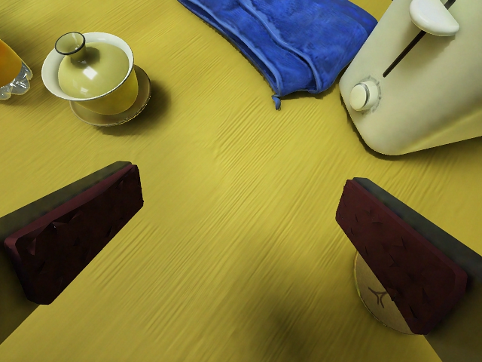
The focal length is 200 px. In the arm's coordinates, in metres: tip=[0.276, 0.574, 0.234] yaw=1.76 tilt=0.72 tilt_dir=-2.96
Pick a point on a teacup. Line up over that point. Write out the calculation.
Teacup: pixel (114, 101)
Spot straight below the gripper: (237, 226)
Gap right in the image ≈ -0.141 m
Gap up in the image ≈ 0.117 m
Image right, in the arm's axes = (cos(yaw), sin(yaw)) = (cos(1.76), sin(1.76)) = (-0.188, 0.982)
Image up, in the arm's axes = (-sin(yaw), cos(yaw)) = (-0.982, -0.188)
Move = gap right · image right + gap up · image up = -0.141 · (-0.188, 0.982) + 0.117 · (-0.982, -0.188) = (-0.088, -0.160) m
Goal = tip + move = (0.276, 0.574) + (-0.088, -0.160) = (0.188, 0.414) m
Distance to move = √((-0.088)² + (-0.160)²) = 0.183 m
Lined up already (within 0.02 m)? 0.183 ≥ 0.02, so no
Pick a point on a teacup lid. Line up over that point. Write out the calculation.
Teacup lid: pixel (97, 59)
Spot straight below the gripper: (237, 226)
Gap right in the image ≈ -0.148 m
Gap up in the image ≈ 0.145 m
Image right, in the arm's axes = (cos(yaw), sin(yaw)) = (cos(1.76), sin(1.76)) = (-0.188, 0.982)
Image up, in the arm's axes = (-sin(yaw), cos(yaw)) = (-0.982, -0.188)
Move = gap right · image right + gap up · image up = -0.148 · (-0.188, 0.982) + 0.145 · (-0.982, -0.188) = (-0.115, -0.173) m
Goal = tip + move = (0.276, 0.574) + (-0.115, -0.173) = (0.161, 0.401) m
Distance to move = √((-0.115)² + (-0.173)²) = 0.208 m
Lined up already (within 0.02 m)? 0.208 ≥ 0.02, so no
